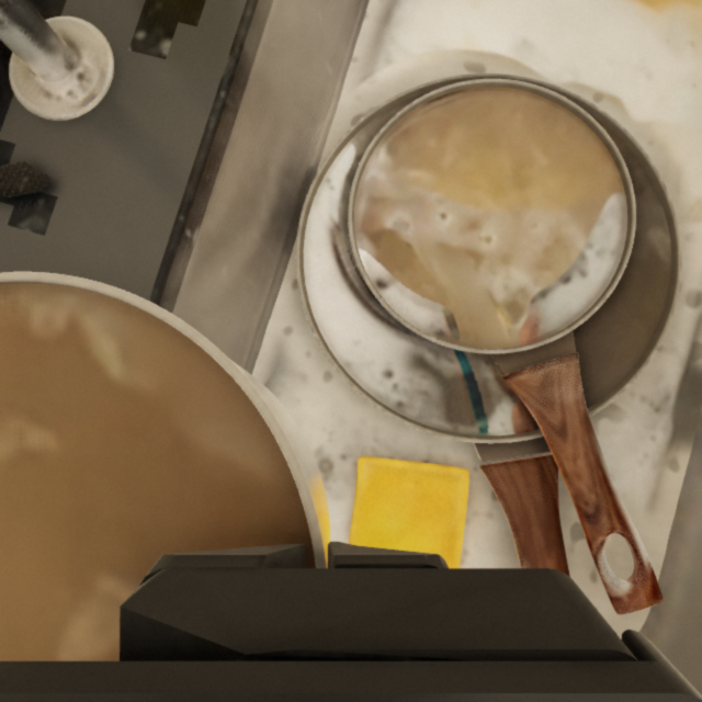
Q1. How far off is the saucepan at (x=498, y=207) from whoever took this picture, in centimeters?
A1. about 38.5 centimeters

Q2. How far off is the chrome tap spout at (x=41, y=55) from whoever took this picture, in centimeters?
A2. about 25.3 centimeters

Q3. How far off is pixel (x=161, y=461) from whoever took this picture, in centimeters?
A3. about 14.9 centimeters

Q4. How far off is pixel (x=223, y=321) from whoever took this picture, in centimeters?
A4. about 35.5 centimeters

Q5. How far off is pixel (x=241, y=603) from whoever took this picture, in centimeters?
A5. about 8.5 centimeters

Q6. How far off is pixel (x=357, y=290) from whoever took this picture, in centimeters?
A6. about 39.6 centimeters

